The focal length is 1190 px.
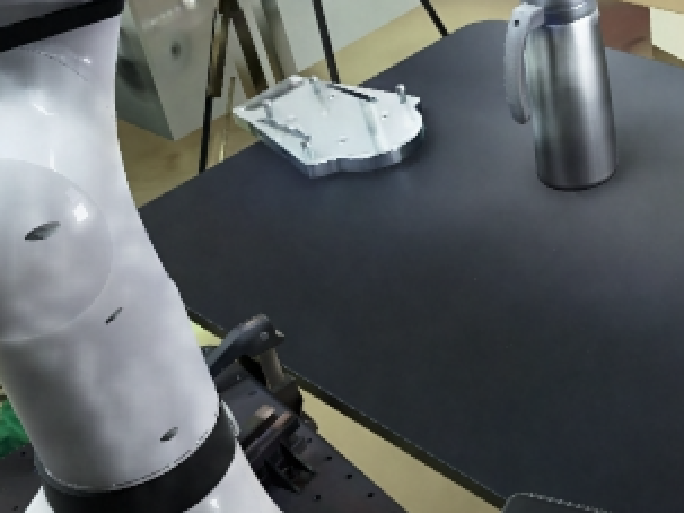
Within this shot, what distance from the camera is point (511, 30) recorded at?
1204mm

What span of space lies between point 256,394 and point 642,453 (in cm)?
34.3

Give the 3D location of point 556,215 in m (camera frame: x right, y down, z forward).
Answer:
(0.232, -0.044, 1.274)

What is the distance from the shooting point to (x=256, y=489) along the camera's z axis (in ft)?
2.563

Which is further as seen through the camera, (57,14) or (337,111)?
(337,111)

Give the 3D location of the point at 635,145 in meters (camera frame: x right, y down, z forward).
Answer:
(0.340, -0.129, 1.360)

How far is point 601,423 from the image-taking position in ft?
3.268

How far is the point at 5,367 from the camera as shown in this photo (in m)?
0.647

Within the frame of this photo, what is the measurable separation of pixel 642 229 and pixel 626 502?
1.270ft

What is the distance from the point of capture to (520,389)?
105.5 centimetres

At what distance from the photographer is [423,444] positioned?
1.025 metres

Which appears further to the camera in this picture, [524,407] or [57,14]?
[524,407]

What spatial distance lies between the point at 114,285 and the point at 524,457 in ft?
1.615

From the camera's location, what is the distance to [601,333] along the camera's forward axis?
1.095 m

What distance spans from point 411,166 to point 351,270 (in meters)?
0.211

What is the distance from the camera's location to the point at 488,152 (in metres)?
1.416

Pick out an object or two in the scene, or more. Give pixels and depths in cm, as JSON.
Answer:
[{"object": "silver cup", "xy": [576, 123], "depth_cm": 125.7}]

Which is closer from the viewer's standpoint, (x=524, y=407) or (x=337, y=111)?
(x=524, y=407)
